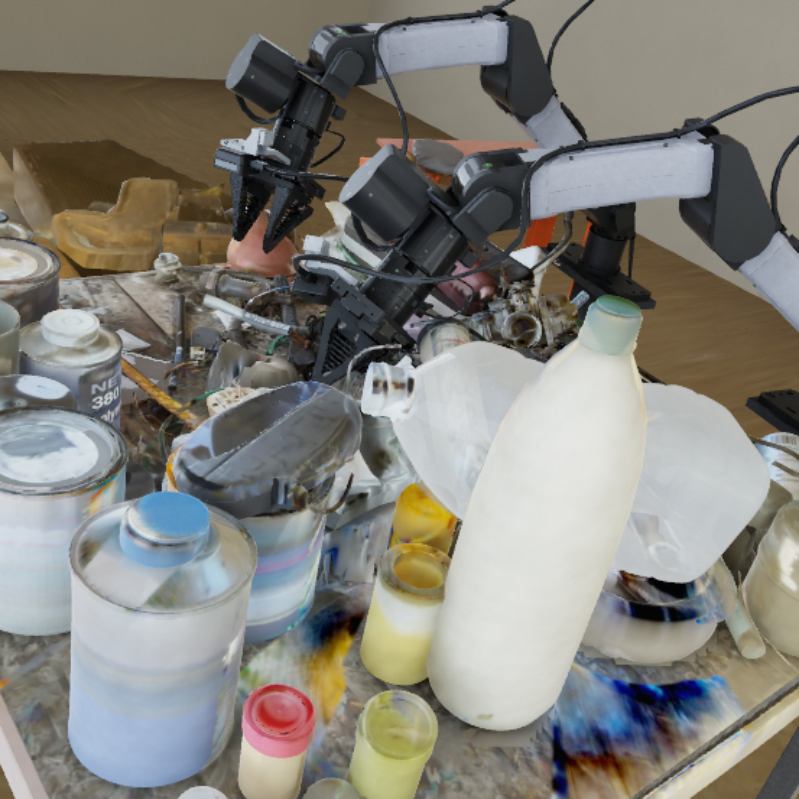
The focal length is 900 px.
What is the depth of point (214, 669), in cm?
51.0
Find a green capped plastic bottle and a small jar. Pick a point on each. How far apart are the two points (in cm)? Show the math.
Green capped plastic bottle: pixel (548, 584), depth ≈ 54.3 cm
Small jar: pixel (395, 757), depth ≈ 51.3 cm
Difference across the image ≈ 13.0 cm
Depth difference = 54.3 − 51.3 = 3.0 cm
Total distance = √(difference across the image² + depth difference²) = √(13.0² + 3.0²) = 13.3 cm
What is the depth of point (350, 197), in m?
0.826
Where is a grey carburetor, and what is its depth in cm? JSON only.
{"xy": [513, 330], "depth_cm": 100.5}
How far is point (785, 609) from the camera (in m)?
0.744
